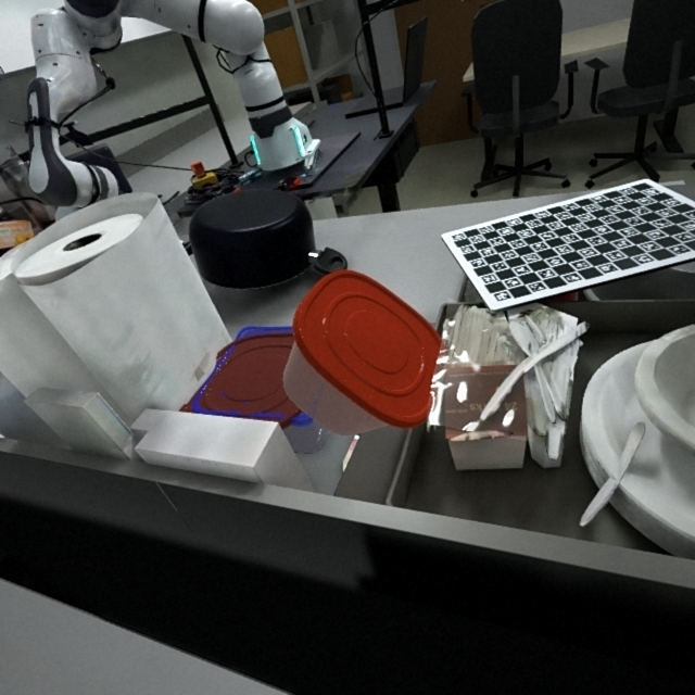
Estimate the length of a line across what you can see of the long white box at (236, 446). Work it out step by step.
True size ≈ 17.9 cm
Endpoints: (129, 428), (296, 457)
Size in the image = √((296 - 129)² + (457 - 428)²) = 169 px
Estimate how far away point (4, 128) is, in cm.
166.9
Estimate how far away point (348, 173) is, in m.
1.190
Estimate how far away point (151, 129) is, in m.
2.291
